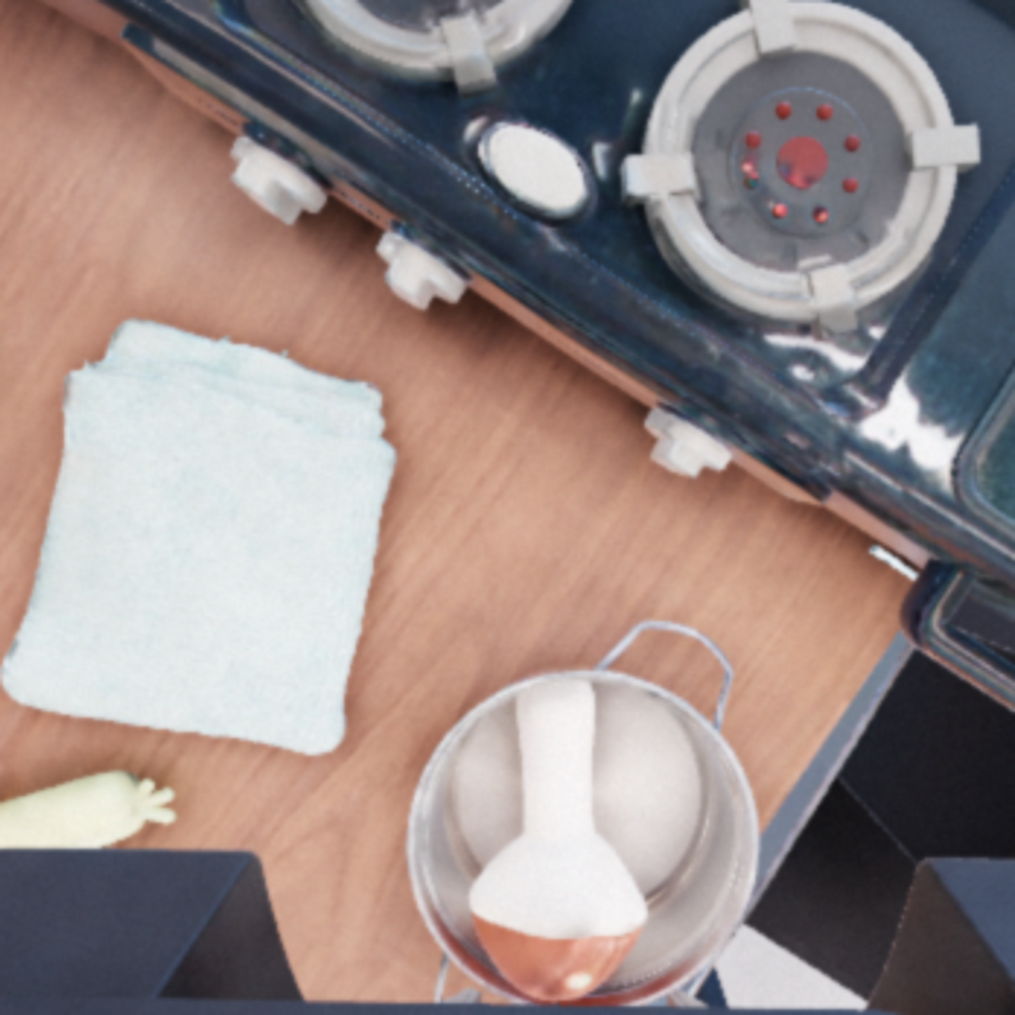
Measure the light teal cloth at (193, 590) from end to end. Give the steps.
True span: about 12.0 cm
Edges: (167, 728), (240, 344)
Apparent span = sqrt((240 - 167)^2 + (728 - 344)^2) = 391 px
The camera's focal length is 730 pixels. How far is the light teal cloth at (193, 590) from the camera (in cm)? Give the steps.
Depth = focal length * true span / apparent span = 730 * 12.0 / 391 = 22.4 cm
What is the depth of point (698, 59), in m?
0.181
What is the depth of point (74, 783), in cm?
22.5
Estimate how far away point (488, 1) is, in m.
0.183
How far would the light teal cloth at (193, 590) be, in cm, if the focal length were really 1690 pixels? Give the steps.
Depth = focal length * true span / apparent span = 1690 * 12.0 / 391 = 51.9 cm
